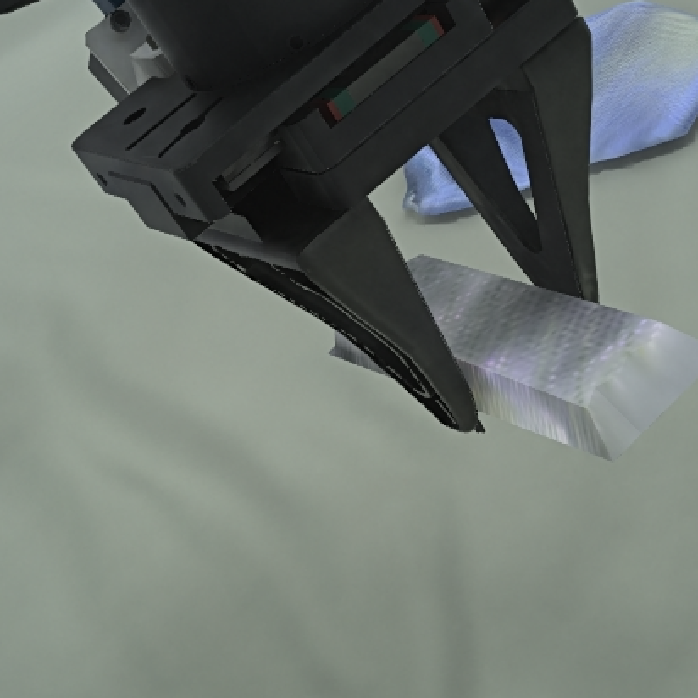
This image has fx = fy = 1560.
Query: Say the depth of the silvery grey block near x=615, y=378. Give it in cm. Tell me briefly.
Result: About 32.0 centimetres.
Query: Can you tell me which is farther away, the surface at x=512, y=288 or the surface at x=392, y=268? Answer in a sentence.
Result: That's the surface at x=512, y=288.
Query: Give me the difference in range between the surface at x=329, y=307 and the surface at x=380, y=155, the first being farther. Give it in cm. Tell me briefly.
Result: Something like 5.3 centimetres.
